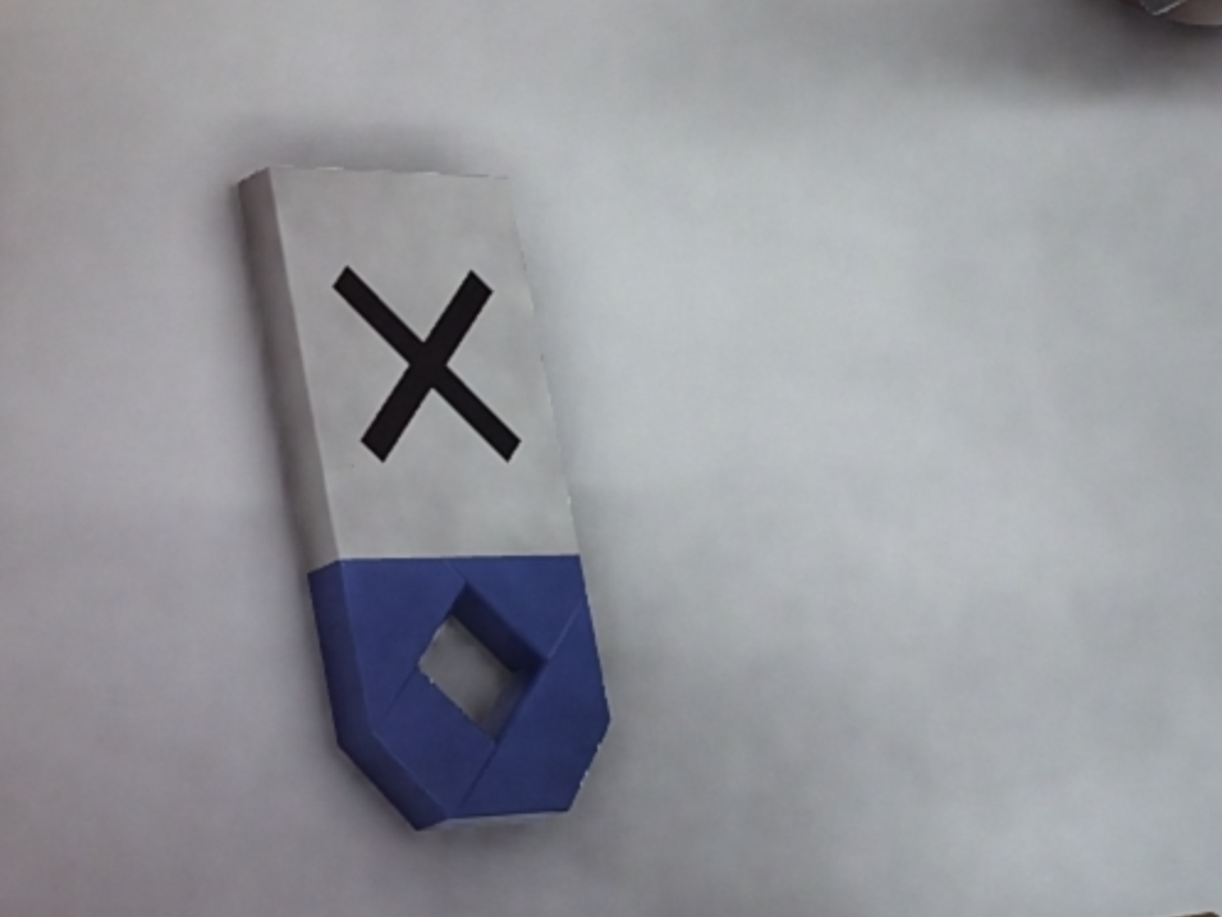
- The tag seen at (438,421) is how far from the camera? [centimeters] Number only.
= 37.6
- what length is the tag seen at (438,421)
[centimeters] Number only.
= 5.3
